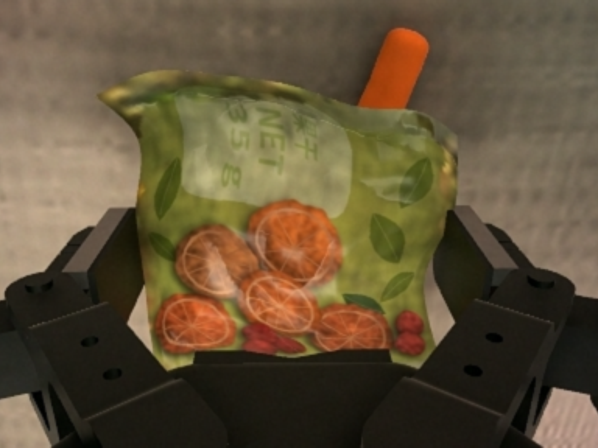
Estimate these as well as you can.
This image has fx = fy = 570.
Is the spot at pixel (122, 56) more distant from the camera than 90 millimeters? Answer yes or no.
Yes.
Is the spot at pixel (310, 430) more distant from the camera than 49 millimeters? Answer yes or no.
Yes.
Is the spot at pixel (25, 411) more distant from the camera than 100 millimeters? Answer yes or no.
Yes.
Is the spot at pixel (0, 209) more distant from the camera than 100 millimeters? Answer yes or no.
Yes.
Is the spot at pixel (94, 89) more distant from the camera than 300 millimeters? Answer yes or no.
No.
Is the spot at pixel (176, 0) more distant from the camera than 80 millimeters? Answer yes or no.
Yes.
